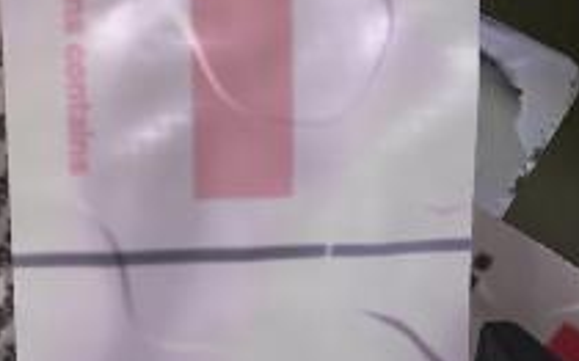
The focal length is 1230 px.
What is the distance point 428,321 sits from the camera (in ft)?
0.38

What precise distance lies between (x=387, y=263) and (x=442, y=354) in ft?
0.04

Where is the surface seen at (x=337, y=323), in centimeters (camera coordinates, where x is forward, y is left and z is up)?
(11.5, -0.4, -1.3)

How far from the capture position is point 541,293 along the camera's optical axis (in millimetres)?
124

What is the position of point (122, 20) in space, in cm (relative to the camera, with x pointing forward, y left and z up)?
(10.6, 1.4, 1.4)

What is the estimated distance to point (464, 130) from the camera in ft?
0.37

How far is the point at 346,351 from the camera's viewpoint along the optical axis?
115mm

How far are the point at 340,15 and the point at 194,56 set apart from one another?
0.01m

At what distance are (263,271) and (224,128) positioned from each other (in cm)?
1.4

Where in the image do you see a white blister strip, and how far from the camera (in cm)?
(183, 202), 11.0 cm

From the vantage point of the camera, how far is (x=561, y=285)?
0.12 meters

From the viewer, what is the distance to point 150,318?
0.11 meters

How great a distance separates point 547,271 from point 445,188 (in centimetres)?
1.7

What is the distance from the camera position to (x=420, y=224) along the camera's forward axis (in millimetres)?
114

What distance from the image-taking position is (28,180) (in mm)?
108
